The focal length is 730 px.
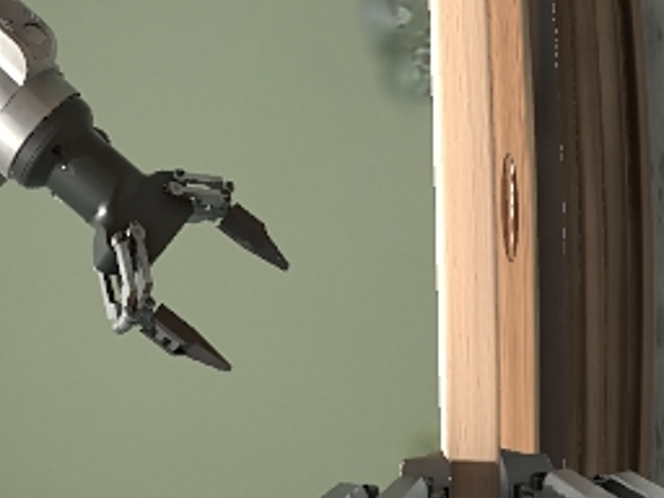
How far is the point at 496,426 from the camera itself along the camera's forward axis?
0.188 meters

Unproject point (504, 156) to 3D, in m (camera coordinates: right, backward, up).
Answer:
(0.113, -0.472, 0.061)

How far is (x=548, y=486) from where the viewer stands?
5.76 inches

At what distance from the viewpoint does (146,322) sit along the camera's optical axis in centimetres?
43.4

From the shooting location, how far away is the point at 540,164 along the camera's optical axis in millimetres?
369

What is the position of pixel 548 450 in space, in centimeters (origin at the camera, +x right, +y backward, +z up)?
(11.6, -37.6, -11.0)

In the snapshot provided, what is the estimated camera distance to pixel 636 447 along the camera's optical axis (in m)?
0.394

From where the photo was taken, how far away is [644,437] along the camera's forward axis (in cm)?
39.3

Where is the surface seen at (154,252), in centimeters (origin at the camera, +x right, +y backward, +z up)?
(-11.2, -45.2, -0.2)

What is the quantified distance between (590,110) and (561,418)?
17.3 cm

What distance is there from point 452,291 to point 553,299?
203mm

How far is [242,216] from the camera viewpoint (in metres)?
0.520

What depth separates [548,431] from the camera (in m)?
0.375

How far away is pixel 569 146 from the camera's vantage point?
39.1cm
